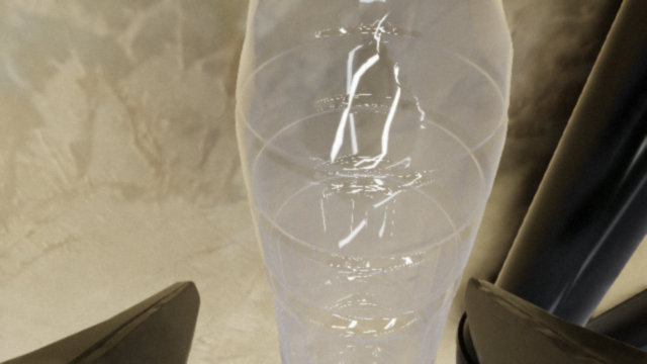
[INFO] measured depth of the point at (97, 315): 0.242 m
[INFO] distance, fingertips to the point at (129, 12): 0.097 m
[INFO] the point at (220, 137) left-right offset from the fingertips: left by 0.038 m
[INFO] the point at (97, 315) horizontal offset from tool tip: left by 0.124 m
